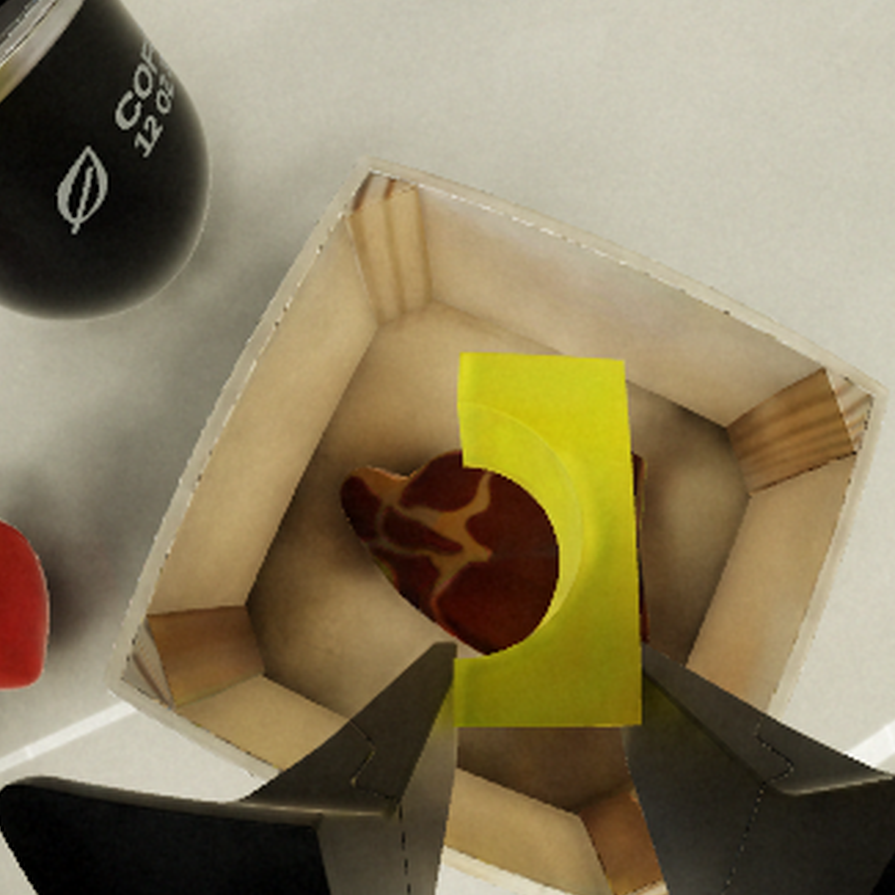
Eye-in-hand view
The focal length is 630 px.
How much distance separates the camera from the black tumbler located at (37,196)?
Options: 22.0 cm | 10.2 cm
=> 10.2 cm
What horizontal-and-vertical displacement aligns the gripper with the black tumbler located at (37,196)?
Options: right 11.1 cm / up 10.0 cm | right 11.1 cm / down 10.0 cm | left 11.1 cm / up 10.0 cm | left 11.1 cm / down 10.0 cm
=> left 11.1 cm / up 10.0 cm
